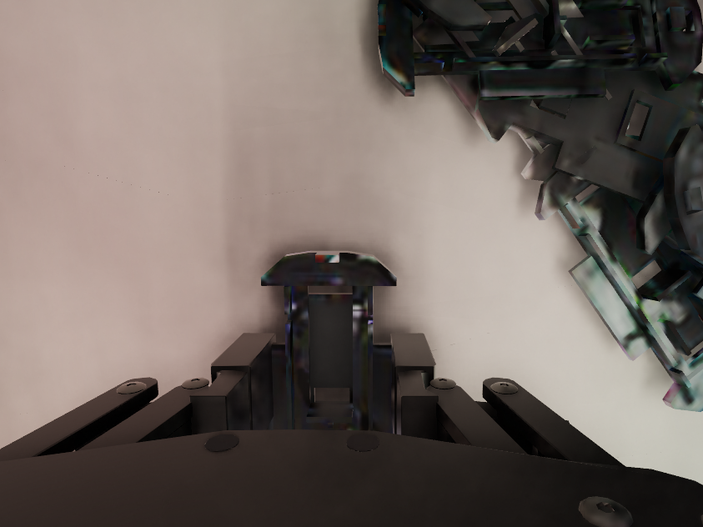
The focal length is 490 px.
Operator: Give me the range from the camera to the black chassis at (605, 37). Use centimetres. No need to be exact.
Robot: About 9 cm
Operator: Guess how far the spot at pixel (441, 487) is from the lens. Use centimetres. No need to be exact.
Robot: About 5 cm
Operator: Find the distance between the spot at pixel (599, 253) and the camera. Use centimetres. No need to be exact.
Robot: About 10 cm
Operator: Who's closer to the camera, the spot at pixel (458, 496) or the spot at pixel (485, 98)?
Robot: The spot at pixel (458, 496)
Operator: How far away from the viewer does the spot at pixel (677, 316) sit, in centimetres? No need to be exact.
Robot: About 11 cm
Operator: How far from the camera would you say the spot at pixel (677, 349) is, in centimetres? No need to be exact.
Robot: About 11 cm
